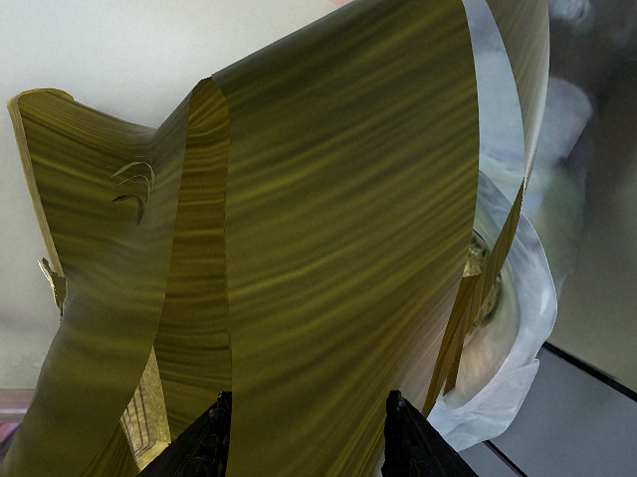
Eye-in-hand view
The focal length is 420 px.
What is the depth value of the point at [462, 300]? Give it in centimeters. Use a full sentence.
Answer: By my estimate, the point at [462, 300] is 16.8cm from the camera.
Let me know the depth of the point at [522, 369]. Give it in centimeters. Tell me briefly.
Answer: The point at [522, 369] sits 72.8cm from the camera.
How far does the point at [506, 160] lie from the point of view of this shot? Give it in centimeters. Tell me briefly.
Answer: Measured from the camera, the point at [506, 160] is 89.0cm away.
